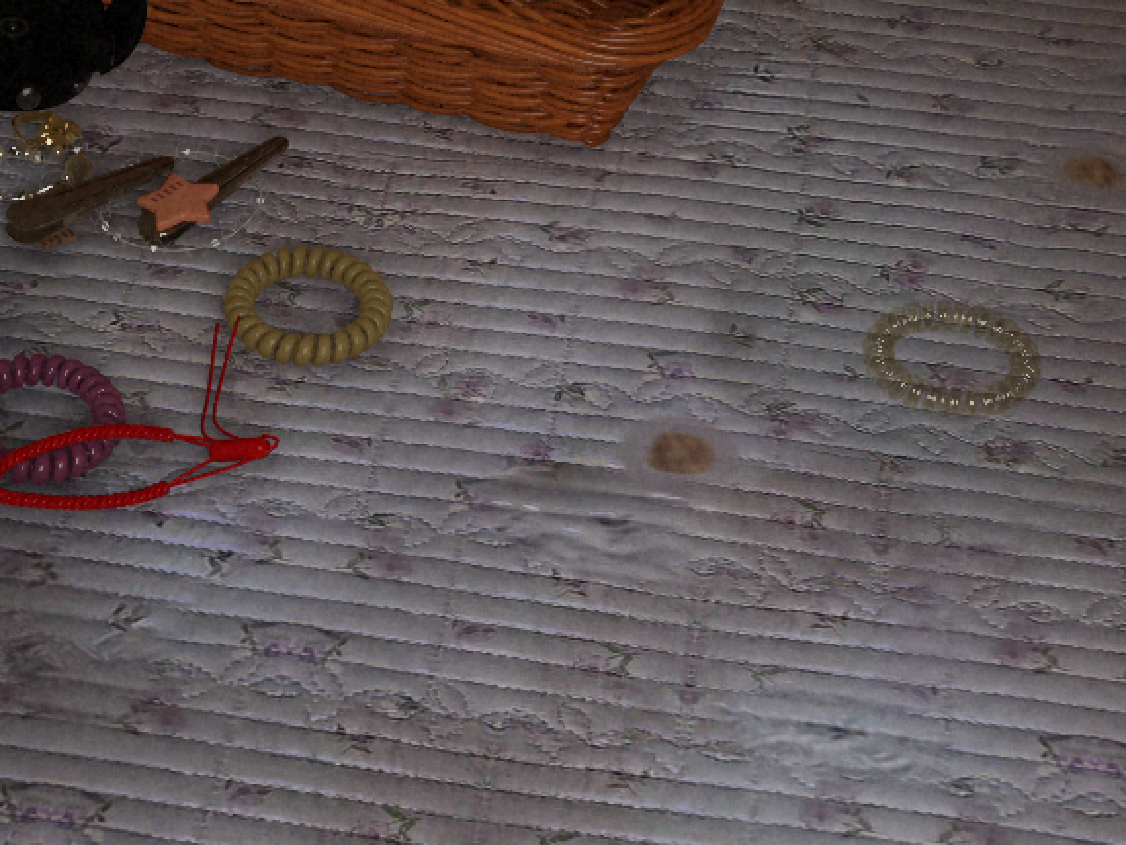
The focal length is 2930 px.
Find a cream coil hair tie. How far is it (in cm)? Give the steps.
Pixel: (321, 263)
Endpoints: (222, 307), (392, 307)
Apparent size = 392 − 222 = 170 px
Real size ≈ 5.3 cm
Distance = focal length × real size ÷ apparent size = 2930 × 5.3 ÷ 170 = 91.3 cm
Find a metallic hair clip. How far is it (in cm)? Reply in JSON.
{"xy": [36, 218], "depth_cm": 93.6}
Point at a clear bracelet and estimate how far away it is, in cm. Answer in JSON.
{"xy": [235, 233], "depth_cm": 94.6}
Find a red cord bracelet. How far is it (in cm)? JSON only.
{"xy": [223, 452], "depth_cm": 85.1}
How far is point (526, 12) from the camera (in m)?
0.947
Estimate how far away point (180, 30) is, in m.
1.018
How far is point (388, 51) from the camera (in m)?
0.992
